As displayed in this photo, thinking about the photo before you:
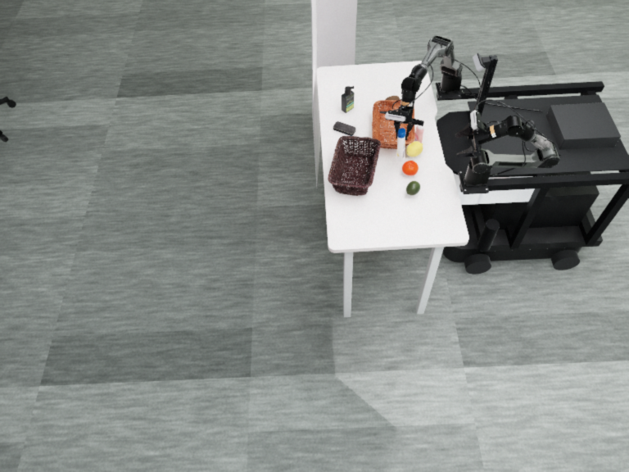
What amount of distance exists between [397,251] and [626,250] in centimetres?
132.2

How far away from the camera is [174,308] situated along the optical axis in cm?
293.6

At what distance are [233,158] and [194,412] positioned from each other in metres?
1.697

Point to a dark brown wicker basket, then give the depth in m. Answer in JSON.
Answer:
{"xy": [341, 152], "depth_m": 2.458}

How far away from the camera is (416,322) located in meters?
2.830

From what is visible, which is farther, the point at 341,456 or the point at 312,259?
the point at 312,259

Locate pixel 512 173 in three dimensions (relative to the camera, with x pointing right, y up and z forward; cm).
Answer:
(90.6, 28.7, 239.1)

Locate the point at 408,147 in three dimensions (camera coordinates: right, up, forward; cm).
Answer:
(44.3, 41.9, 246.4)

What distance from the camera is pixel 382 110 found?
2651 mm

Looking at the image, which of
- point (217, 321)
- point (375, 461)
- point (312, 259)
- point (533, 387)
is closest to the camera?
point (375, 461)

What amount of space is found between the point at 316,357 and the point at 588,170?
62.75 inches

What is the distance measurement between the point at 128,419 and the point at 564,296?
2.394 m

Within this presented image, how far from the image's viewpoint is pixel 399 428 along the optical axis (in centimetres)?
252.6

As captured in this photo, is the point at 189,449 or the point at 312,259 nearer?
the point at 189,449

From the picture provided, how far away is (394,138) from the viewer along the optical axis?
2.549 m

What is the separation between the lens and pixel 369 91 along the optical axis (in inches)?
109.01

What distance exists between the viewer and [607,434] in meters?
2.471

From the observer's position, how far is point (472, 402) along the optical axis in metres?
2.579
